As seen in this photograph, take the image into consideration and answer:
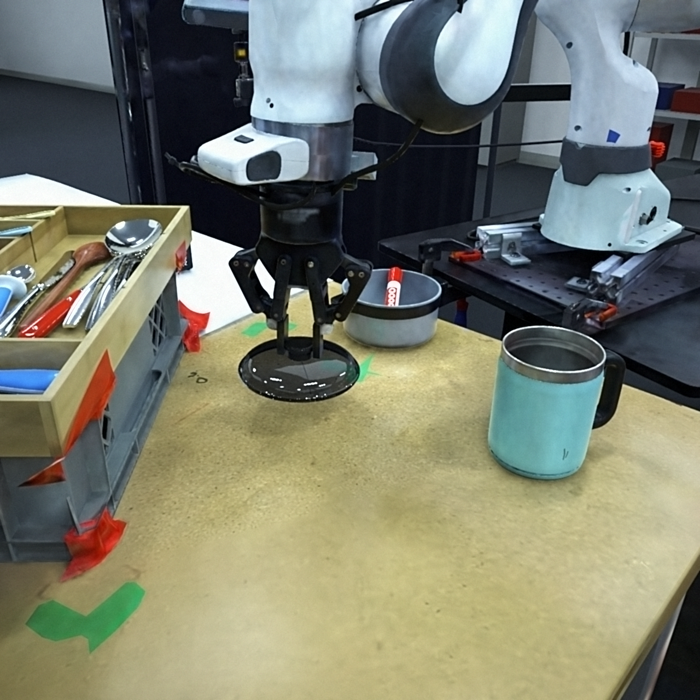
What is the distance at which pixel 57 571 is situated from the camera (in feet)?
1.653

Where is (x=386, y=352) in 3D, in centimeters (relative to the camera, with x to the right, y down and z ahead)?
(4.4, 0.3, 82.2)

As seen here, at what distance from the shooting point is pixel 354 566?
0.512 metres

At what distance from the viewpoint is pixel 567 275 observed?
101.1cm

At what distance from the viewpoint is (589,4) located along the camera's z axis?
84.1cm

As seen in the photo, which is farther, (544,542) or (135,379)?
(135,379)

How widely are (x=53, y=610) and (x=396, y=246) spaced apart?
80.3cm

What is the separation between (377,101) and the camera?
1.870 feet

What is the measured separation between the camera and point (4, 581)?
494 millimetres

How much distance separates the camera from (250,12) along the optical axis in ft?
1.740

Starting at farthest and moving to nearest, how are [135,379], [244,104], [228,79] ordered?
1. [228,79]
2. [244,104]
3. [135,379]

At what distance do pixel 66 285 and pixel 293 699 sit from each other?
442 millimetres

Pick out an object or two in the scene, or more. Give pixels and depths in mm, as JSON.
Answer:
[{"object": "teal mug", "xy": [532, 444], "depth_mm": 587}, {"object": "metal spoon", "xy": [132, 235], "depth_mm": 763}, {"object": "pot lid", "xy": [308, 385], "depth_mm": 640}]

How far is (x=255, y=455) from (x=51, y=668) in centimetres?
25.0

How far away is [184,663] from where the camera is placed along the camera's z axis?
0.436m

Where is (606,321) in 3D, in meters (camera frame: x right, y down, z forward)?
(0.330, -0.037, 0.871)

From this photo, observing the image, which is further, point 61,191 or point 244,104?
point 61,191

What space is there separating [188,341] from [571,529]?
49.2 cm
